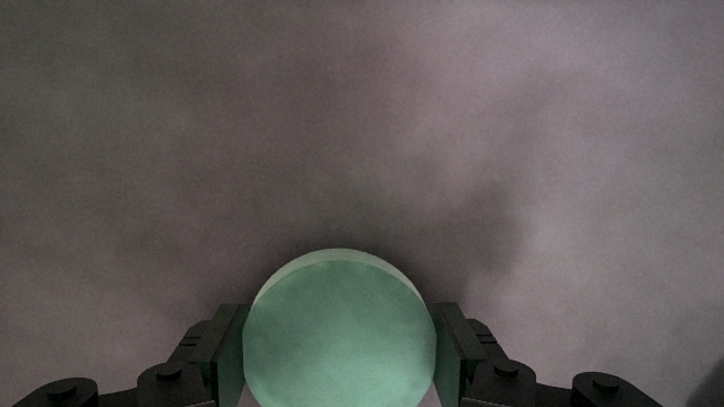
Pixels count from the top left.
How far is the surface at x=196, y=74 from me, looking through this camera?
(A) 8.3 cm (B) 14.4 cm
B
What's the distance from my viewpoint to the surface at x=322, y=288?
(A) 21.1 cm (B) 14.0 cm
B
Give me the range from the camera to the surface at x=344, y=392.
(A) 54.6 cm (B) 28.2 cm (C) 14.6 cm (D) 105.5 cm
C
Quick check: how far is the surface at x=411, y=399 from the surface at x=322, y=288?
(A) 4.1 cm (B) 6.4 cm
A
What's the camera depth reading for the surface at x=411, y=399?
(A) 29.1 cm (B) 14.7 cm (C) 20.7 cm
B
